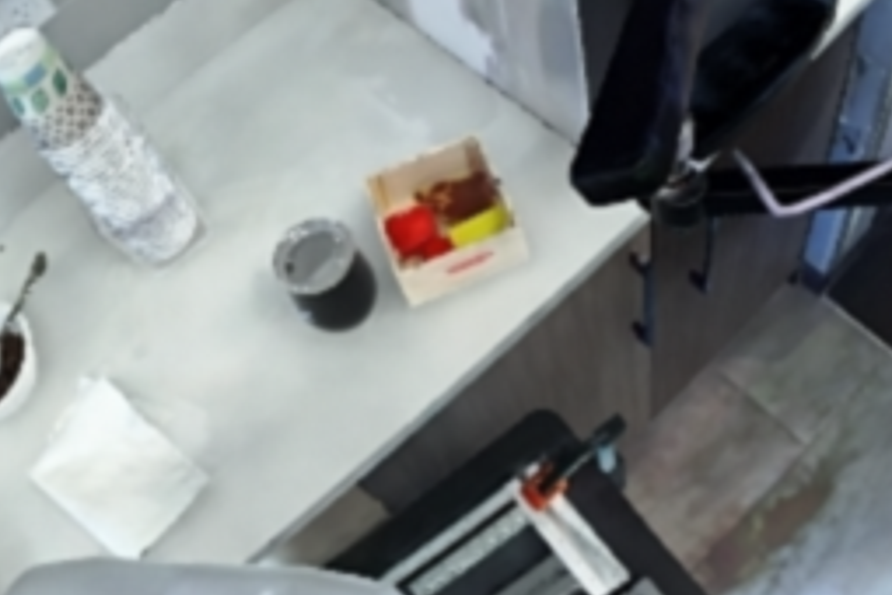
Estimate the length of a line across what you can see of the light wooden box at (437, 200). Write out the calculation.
Physical size ≈ 14.9 cm
Endpoints: (418, 154), (471, 282)
Size in pixels = √((471 - 418)² + (282 - 154)²) = 139 px
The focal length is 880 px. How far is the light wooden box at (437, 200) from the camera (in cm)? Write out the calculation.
Distance from the camera = focal length · physical size / size in pixels = 880 · 14.9 / 139 = 94.3 cm
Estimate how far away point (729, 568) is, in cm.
145.3
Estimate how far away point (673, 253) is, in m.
1.089
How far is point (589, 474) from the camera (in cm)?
81.2
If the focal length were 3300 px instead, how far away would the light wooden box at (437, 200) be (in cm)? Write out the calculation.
Distance from the camera = focal length · physical size / size in pixels = 3300 · 14.9 / 139 = 353.7 cm
